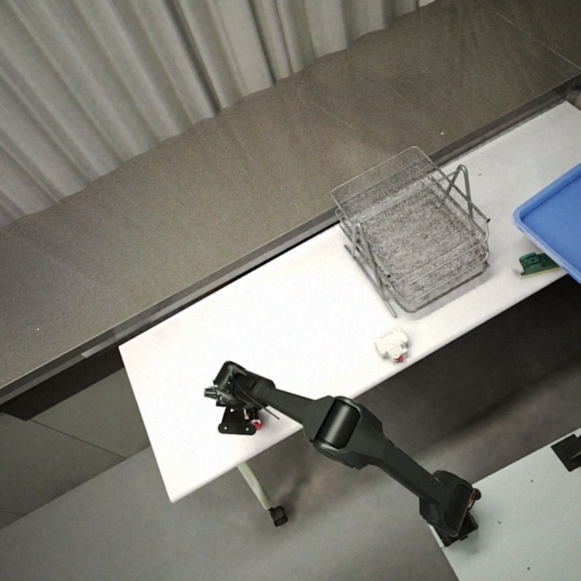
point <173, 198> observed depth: 157 cm.
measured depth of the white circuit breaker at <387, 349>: 124 cm.
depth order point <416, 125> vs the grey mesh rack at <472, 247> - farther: Point <416, 125>.
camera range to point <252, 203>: 149 cm.
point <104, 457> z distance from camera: 198 cm.
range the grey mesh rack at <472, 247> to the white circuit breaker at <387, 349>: 32 cm.
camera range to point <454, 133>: 145 cm.
